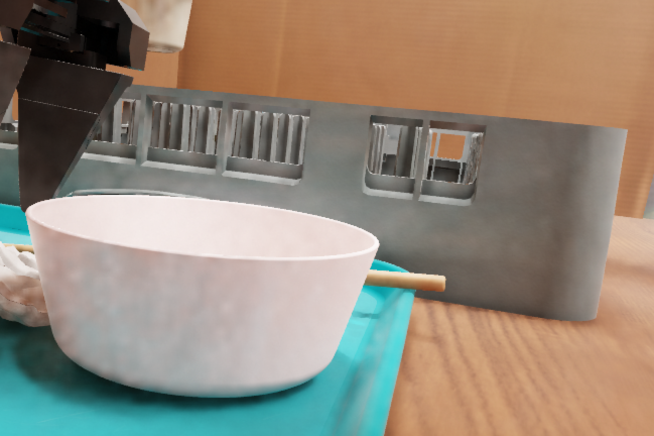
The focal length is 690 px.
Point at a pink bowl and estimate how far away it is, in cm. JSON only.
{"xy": [247, 276], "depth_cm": 18.4}
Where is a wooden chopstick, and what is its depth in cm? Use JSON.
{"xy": [430, 285], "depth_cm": 30.9}
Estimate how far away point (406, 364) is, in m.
0.276
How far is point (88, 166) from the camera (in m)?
0.436
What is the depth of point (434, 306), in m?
0.376
